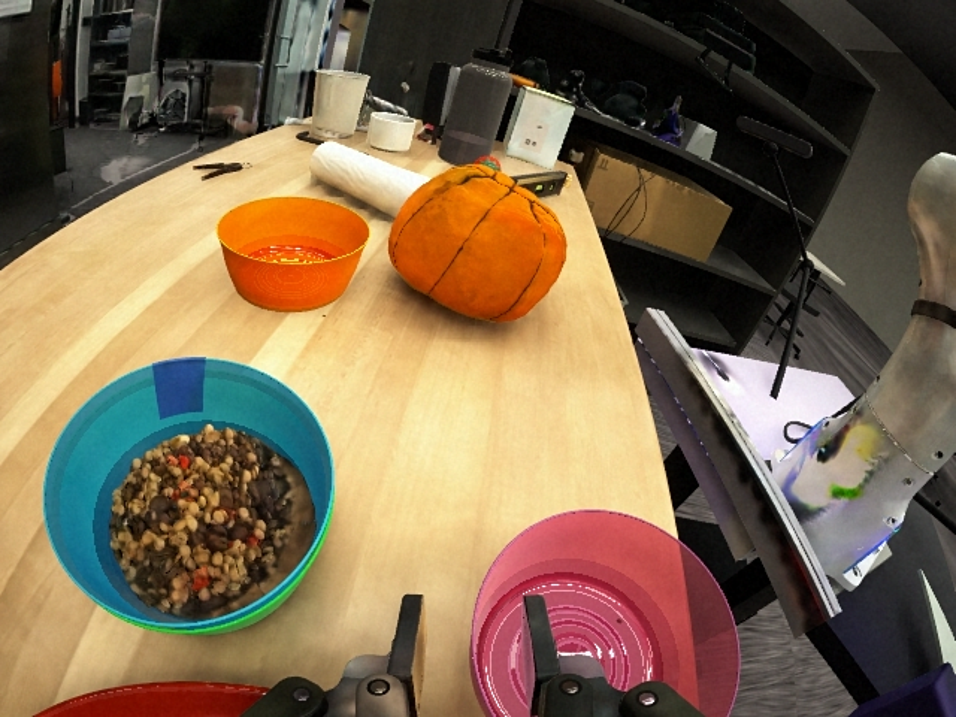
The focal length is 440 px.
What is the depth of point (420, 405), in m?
0.27
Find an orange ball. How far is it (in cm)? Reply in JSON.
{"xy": [456, 226], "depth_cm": 29.4}
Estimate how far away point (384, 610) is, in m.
0.17
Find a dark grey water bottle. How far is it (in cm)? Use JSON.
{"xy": [463, 124], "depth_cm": 66.2}
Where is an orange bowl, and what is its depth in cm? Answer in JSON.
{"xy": [278, 265], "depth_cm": 26.0}
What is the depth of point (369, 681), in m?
0.09
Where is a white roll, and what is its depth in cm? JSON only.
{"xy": [363, 182], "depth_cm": 44.9}
